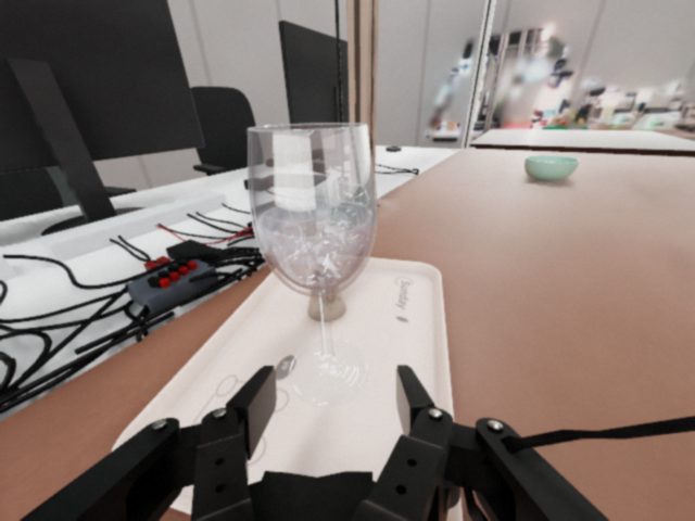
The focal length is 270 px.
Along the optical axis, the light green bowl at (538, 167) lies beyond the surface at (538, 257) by 373 millimeters.
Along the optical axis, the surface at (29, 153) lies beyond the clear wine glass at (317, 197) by 369 millimeters.
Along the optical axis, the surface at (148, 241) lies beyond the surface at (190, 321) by 216 millimeters.
